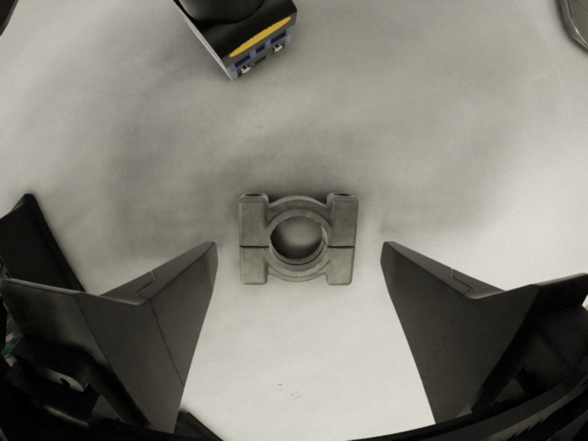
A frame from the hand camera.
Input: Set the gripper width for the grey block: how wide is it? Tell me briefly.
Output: About 4.7 centimeters.
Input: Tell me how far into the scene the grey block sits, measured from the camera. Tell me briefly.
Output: 11.1 centimeters, roughly.
